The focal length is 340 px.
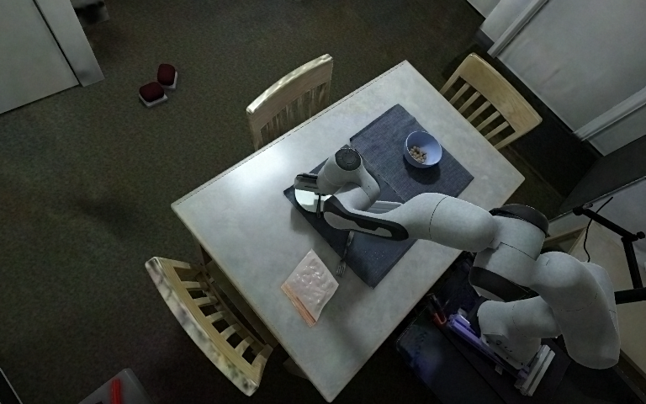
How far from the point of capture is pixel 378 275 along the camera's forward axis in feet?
3.767

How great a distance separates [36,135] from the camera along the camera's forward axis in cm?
178.1

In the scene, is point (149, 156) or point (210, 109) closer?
point (149, 156)

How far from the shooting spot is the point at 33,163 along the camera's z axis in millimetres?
1725

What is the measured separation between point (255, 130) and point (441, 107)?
2.788ft

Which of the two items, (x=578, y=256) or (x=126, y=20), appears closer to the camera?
(x=578, y=256)

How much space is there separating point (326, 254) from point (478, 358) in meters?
0.606

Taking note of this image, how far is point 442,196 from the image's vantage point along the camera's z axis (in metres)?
0.770

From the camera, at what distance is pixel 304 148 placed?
4.163ft

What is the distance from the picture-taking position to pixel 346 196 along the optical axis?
0.907 metres

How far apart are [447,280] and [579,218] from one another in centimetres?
153.3

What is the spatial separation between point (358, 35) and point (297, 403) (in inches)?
98.70

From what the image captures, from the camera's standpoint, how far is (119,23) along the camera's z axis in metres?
2.173

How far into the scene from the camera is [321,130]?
132.1 cm

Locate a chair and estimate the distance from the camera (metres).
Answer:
[179, 292], 0.878 metres

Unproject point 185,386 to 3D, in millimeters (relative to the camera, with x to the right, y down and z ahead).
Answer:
(-609, 818, 1528)

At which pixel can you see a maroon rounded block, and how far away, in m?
[154,97], 1.959 m

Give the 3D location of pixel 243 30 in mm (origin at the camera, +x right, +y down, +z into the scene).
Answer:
(-554, -1194, 2405)

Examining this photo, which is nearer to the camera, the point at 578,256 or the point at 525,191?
the point at 578,256
